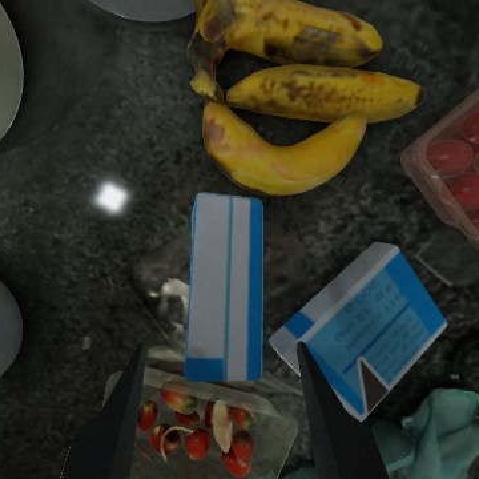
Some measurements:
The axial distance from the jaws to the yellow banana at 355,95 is 14.1 cm.
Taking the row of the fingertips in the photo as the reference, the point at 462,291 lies above it.
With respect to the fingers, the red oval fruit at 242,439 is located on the right.
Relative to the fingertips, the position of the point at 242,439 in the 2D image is lower.
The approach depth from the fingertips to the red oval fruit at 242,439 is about 2.8 cm.
